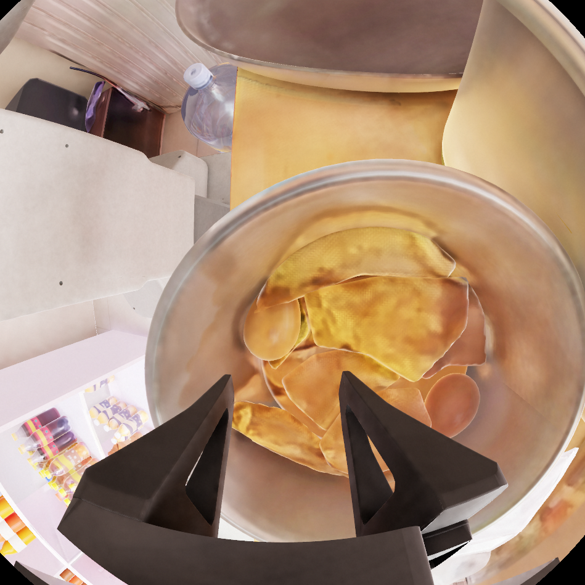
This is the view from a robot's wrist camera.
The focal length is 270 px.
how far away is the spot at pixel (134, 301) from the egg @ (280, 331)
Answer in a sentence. As the crow flies, the egg @ (280, 331) to the spot at pixel (134, 301) is 694 mm.
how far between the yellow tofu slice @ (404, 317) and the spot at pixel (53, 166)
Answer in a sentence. The actual distance between the yellow tofu slice @ (404, 317) and the spot at pixel (53, 166) is close to 311 mm.
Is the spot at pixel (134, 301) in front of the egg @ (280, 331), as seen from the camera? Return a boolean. false
